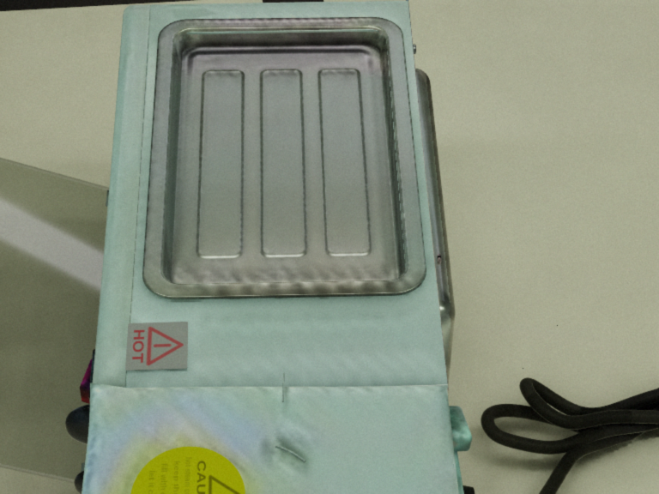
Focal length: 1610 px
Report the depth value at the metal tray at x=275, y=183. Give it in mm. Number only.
910

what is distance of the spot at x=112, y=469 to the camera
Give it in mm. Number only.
758

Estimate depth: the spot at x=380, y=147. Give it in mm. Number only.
932

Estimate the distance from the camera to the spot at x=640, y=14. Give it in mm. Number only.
1342

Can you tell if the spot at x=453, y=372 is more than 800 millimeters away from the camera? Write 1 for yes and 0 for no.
1

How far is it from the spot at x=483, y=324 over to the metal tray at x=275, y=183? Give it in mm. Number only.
251

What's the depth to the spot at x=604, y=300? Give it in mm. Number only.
1119

